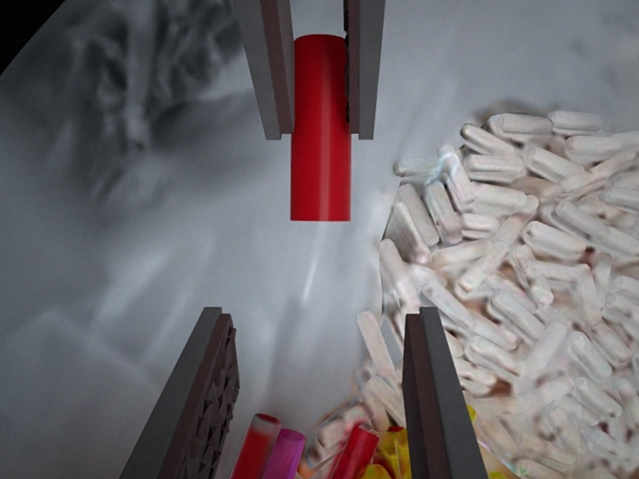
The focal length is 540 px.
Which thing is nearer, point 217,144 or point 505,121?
point 217,144

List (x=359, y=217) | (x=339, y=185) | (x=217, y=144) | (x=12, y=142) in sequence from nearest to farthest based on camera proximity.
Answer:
1. (x=339, y=185)
2. (x=12, y=142)
3. (x=217, y=144)
4. (x=359, y=217)

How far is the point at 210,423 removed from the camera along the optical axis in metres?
0.095

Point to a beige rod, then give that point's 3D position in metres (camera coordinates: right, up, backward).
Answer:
[445, 215], at (0.062, 0.012, -0.262)

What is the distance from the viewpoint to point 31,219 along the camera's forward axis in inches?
8.94

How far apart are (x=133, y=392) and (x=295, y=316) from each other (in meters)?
0.078

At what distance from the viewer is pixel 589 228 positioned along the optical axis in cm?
27.6

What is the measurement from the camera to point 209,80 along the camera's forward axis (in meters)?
0.243

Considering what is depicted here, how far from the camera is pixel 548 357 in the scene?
10.68 inches

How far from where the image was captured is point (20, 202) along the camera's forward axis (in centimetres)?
22.5

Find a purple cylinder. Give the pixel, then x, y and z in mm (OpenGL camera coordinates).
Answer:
[281, 459], at (-17, -99, -247)

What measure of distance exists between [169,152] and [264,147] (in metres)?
0.041

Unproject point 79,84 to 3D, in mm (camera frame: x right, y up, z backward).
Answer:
(-96, 62, -224)

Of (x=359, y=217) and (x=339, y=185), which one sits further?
(x=359, y=217)

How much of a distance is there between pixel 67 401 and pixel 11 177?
0.310 feet

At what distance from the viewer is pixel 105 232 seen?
0.235 m

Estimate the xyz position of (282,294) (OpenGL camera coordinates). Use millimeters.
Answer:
(-17, -26, -257)

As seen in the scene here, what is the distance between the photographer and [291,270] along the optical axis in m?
0.258

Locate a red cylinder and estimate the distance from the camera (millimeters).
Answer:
(341,476), 246 millimeters

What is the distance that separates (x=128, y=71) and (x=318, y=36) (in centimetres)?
13.2
